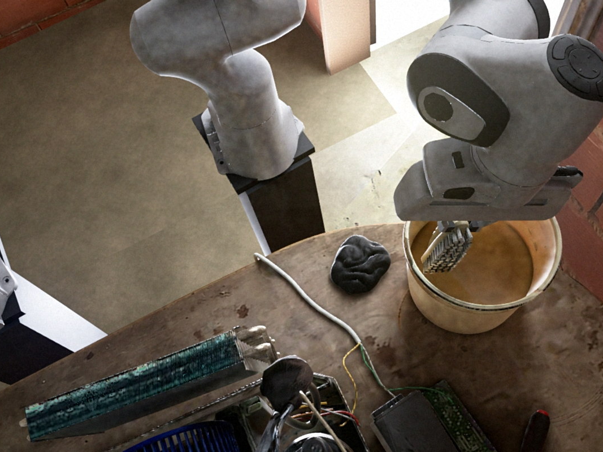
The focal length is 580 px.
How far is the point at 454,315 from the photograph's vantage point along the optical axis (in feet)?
2.784

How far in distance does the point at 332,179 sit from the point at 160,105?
756 mm

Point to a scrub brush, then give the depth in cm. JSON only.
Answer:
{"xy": [439, 248], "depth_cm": 78.3}

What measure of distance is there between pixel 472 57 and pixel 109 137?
6.211ft

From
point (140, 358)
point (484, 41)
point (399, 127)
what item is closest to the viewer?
point (484, 41)

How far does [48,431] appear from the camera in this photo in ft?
2.257

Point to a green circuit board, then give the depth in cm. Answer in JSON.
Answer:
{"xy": [471, 434], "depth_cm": 85.9}

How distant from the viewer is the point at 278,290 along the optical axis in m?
1.003

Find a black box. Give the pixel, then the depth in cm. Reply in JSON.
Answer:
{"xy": [426, 430], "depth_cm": 81.7}

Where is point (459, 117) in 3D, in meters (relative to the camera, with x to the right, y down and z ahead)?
(0.150, -0.104, 0.562)

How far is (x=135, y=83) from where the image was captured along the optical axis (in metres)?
2.310

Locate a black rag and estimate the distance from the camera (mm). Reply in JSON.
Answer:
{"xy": [347, 269], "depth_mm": 977}

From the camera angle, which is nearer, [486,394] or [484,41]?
[484,41]

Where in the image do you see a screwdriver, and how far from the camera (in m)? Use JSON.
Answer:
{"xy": [538, 437], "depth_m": 0.829}

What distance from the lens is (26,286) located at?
1.163 meters

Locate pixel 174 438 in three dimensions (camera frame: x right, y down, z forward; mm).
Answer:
(-195, 325, 890)

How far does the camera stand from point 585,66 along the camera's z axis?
0.513 meters

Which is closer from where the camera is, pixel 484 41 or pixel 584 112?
pixel 584 112

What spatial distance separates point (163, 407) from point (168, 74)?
1.586 ft

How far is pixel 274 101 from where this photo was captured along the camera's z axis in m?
0.975

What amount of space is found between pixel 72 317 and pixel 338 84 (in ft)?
4.267

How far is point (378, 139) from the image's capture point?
2050 millimetres

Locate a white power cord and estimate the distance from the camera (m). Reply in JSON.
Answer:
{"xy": [353, 334], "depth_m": 0.946}
